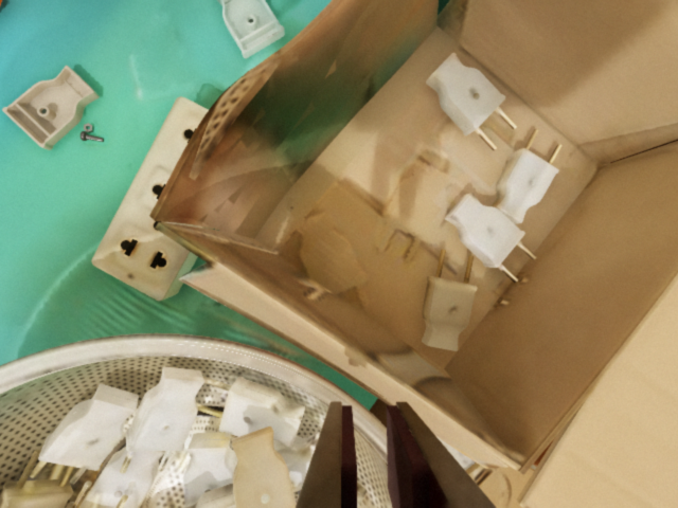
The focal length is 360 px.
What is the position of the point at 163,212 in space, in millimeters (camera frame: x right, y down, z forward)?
(-62, -15, 130)

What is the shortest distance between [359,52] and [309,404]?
0.190 metres

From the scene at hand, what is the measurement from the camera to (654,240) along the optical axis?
161mm

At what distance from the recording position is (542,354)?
17.2cm

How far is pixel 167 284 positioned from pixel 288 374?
9.1 centimetres

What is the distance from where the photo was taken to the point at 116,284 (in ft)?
0.700

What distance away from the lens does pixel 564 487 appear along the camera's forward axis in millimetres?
144

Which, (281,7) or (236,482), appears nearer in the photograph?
(236,482)

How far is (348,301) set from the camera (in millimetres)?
226

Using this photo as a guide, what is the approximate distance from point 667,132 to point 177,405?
300 mm

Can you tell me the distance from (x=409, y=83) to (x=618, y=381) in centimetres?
19.4

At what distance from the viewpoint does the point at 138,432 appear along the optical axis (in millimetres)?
183

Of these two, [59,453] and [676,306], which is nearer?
[676,306]

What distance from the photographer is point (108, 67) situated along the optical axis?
0.212 m

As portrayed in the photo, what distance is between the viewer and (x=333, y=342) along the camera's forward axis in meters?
0.133

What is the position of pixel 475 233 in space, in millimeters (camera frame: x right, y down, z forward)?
(83, -13, 220)

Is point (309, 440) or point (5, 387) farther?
point (309, 440)
